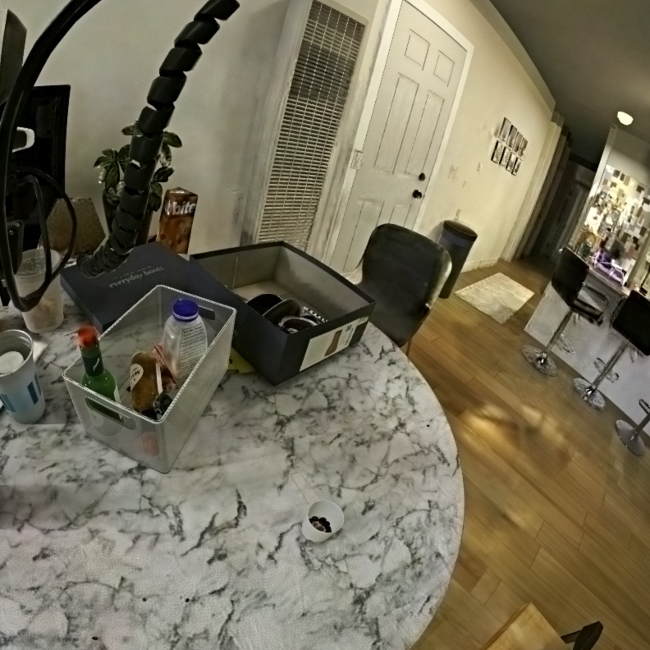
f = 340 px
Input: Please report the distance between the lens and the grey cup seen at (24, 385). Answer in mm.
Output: Estimated at 326 mm.
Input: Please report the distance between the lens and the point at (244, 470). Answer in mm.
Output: Estimated at 445 mm.
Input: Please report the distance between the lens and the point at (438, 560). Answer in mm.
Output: Estimated at 391 mm.
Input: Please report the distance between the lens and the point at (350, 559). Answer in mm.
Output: Estimated at 373 mm.
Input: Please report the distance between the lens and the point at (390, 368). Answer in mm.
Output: Estimated at 735 mm.
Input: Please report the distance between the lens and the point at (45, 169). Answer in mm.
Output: Estimated at 691 mm.
